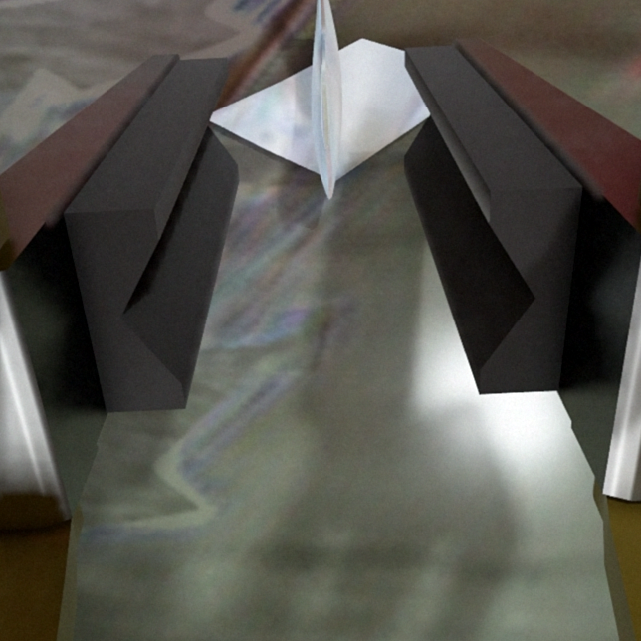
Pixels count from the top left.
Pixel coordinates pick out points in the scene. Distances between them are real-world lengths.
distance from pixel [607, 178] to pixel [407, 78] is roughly 106 mm
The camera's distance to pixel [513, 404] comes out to 151 mm.
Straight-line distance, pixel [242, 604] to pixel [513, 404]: 63 mm.
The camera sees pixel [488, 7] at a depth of 168 mm.
